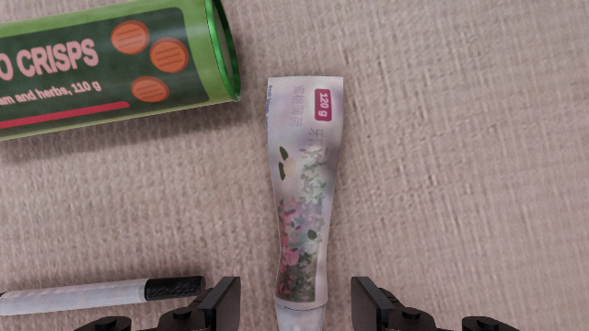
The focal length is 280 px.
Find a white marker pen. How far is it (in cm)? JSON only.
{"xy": [122, 294], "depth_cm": 18.9}
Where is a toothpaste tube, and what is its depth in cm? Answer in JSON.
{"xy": [304, 198], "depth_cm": 17.3}
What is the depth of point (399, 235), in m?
0.207
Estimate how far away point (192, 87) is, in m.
0.159
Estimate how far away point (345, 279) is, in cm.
20.6
